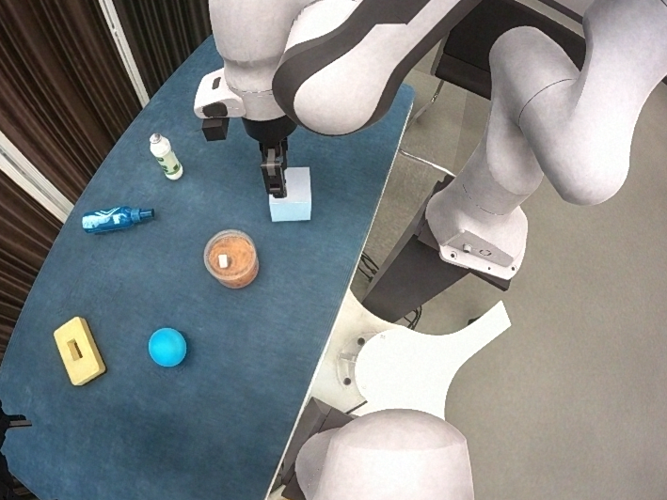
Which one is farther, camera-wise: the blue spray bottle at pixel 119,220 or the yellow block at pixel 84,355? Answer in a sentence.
Of the pair the blue spray bottle at pixel 119,220 and the yellow block at pixel 84,355, the one farther out is the blue spray bottle.

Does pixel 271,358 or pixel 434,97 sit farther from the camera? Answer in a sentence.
Of pixel 271,358 and pixel 434,97, the more remote from the camera is pixel 434,97.

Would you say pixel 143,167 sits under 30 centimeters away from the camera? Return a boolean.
false

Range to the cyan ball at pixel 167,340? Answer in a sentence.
The distance between the lens and the cyan ball at pixel 167,340 is 49.0 centimeters.

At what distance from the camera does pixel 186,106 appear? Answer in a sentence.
Looking through the camera, pixel 186,106 is about 72.0 centimeters away.

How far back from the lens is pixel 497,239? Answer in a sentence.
Relative to the camera, pixel 497,239 sits at a depth of 56.2 centimeters.

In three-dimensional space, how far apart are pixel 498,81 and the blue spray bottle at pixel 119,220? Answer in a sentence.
The segment joining pixel 498,81 and the blue spray bottle at pixel 119,220 has a length of 65.2 centimeters.

